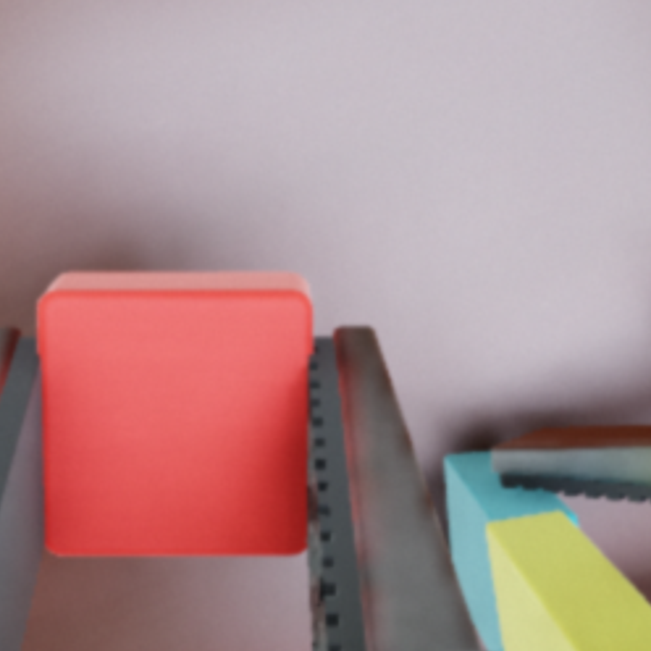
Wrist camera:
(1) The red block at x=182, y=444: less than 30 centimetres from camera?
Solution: Yep
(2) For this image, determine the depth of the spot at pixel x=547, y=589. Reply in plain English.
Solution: The camera depth at the spot at pixel x=547, y=589 is 23.0 centimetres.
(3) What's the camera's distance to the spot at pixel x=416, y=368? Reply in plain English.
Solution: The camera is separated from the spot at pixel x=416, y=368 by 32.9 centimetres.
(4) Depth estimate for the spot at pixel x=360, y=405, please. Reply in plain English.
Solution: The z-distance from the camera to the spot at pixel x=360, y=405 is 16.1 centimetres.
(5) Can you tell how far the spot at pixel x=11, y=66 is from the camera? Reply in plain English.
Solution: The camera sees the spot at pixel x=11, y=66 at a depth of 31.8 centimetres.
